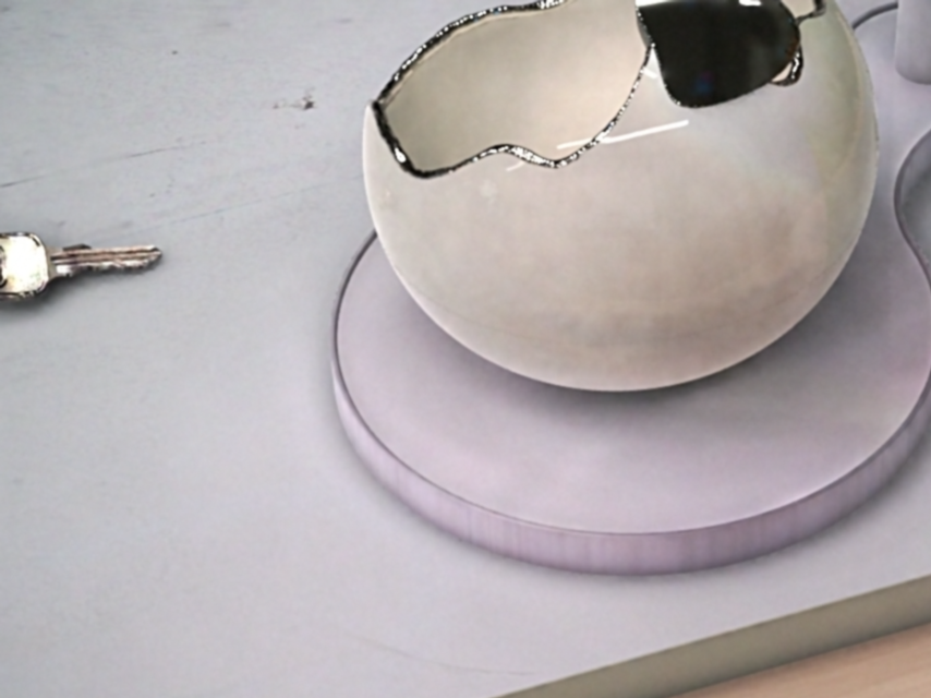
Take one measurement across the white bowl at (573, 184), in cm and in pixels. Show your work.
Actual span ≈ 13.0 cm
Opposite edges: (366, 195), (873, 195)
Span in the image = 873 - 366 = 507 px
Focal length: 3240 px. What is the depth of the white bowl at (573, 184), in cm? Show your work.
Distance from the camera = focal length × actual span / span in the image = 3240 × 13.0 / 507 = 83.1 cm
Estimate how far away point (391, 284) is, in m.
0.897
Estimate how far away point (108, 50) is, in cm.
100.2
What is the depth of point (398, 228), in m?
0.824
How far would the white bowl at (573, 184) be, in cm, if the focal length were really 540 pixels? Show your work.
Distance from the camera = focal length × actual span / span in the image = 540 × 13.0 / 507 = 13.8 cm
